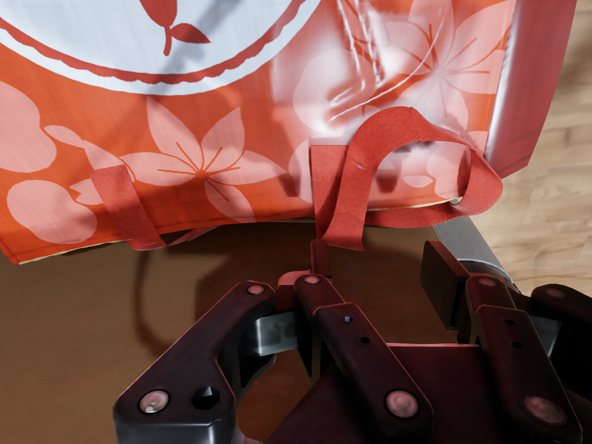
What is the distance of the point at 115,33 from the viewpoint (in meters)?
0.150

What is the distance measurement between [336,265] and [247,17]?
16.3 cm

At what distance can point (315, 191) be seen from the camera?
0.189 metres

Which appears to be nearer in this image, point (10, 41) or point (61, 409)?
point (10, 41)

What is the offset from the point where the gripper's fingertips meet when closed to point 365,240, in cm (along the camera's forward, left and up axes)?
(10.8, -1.7, 0.3)

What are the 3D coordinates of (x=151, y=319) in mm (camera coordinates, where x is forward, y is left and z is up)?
(225, 88, -59)

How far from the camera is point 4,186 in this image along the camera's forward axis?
187 mm

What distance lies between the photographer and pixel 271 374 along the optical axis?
193 millimetres

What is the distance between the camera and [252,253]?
10.68 inches

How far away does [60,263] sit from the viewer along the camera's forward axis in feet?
0.904

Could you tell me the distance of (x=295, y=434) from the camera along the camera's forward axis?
0.070 metres

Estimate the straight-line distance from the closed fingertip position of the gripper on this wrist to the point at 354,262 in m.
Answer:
0.089

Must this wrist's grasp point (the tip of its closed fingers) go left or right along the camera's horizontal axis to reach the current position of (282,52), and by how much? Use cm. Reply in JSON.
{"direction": "left", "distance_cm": 4.0}

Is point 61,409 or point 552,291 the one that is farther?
point 61,409

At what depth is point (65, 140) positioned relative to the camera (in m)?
0.173

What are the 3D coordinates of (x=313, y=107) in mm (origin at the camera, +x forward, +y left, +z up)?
(169, -8, 52)

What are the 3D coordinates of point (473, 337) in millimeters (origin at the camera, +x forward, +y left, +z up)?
(101, -49, -32)

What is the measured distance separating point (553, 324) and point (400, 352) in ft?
0.182

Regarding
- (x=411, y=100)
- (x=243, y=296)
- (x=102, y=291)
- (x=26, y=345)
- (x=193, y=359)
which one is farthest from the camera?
(x=102, y=291)

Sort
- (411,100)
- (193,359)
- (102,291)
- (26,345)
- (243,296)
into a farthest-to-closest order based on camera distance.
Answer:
(102,291), (26,345), (411,100), (243,296), (193,359)

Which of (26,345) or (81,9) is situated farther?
(26,345)

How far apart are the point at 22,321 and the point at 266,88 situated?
20.8 centimetres

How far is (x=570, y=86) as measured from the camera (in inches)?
26.73

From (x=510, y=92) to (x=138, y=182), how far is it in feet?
0.599

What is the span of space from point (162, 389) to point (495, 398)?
0.067 meters

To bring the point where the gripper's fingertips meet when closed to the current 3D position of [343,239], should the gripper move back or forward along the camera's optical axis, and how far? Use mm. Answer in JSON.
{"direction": "forward", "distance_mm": 22}

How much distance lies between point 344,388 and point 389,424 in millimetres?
18
